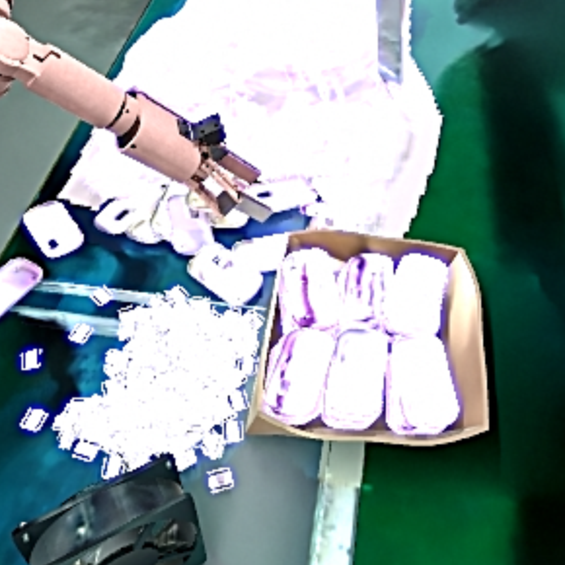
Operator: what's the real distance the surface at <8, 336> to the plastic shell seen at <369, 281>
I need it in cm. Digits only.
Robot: 37.8
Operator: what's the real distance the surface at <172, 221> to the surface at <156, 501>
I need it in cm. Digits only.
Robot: 38.7
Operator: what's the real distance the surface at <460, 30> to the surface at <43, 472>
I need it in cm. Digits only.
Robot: 86.6
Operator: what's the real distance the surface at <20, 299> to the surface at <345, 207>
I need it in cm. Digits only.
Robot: 37.7
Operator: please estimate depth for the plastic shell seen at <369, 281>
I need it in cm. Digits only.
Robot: 78.4
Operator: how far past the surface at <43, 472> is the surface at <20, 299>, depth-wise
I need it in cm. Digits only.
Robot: 12.6
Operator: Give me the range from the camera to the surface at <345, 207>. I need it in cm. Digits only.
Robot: 88.9
